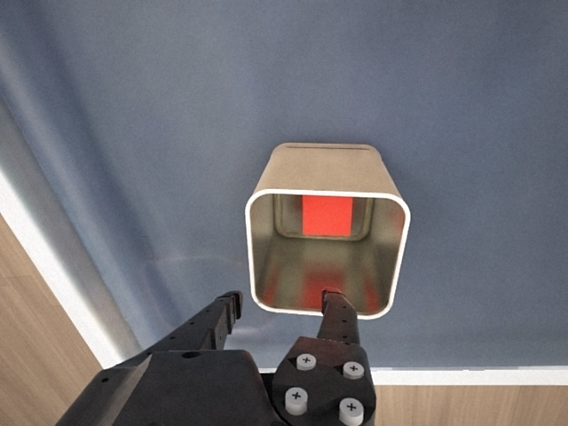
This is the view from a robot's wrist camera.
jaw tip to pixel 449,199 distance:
5.8 inches.
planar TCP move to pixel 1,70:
7.0 inches left, 4.6 inches up.
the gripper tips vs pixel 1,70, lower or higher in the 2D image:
Lower.
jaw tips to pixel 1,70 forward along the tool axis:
3.2 inches.
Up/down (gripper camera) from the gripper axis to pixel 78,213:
Up.
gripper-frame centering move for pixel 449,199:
4.7 inches right, 1.3 inches up.
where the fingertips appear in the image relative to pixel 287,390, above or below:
Above.
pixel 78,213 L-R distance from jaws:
6.2 inches left.
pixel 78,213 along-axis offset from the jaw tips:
4.2 inches.
